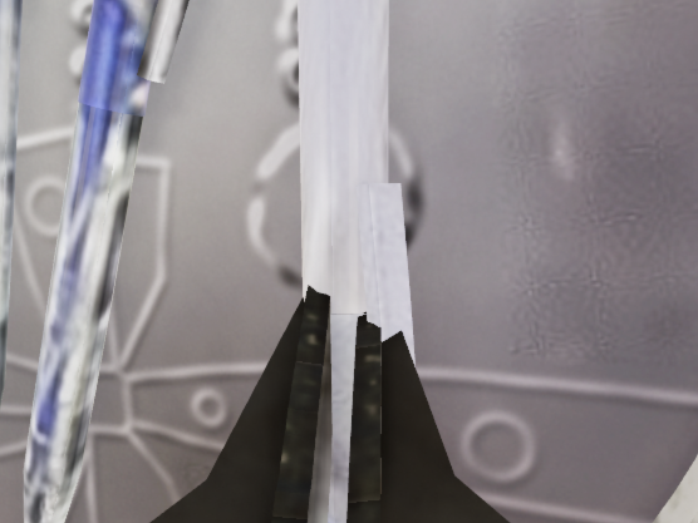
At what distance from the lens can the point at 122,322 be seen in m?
0.13

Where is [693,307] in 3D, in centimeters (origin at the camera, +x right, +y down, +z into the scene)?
(4.9, 0.7, 9.7)

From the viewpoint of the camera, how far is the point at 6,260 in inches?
4.94

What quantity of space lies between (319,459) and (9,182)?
8.8 centimetres

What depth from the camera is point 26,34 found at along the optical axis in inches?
4.90

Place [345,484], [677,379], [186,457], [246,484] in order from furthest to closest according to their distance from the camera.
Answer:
[186,457] → [677,379] → [345,484] → [246,484]

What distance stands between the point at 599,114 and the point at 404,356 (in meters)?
0.05

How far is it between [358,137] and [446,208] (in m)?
0.04

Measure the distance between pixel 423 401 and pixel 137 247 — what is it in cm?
7.5

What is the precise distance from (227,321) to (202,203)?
0.80 inches

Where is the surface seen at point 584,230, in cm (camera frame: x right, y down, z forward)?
(3.4, -0.5, 10.1)

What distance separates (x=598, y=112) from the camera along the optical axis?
3.86 inches

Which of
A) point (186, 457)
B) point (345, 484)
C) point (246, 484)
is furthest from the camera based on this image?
point (186, 457)

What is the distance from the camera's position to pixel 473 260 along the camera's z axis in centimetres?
10.6

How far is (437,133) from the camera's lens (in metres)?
0.10

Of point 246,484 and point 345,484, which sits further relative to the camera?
point 345,484

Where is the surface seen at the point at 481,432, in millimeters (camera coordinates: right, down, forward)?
(21, 27, 109)

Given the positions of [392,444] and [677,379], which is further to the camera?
[677,379]

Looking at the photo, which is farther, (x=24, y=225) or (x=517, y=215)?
(x=24, y=225)

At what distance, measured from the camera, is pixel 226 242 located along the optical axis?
118mm

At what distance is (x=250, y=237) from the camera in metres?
0.12

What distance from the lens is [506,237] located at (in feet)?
0.34

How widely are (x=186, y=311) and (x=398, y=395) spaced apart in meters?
0.07
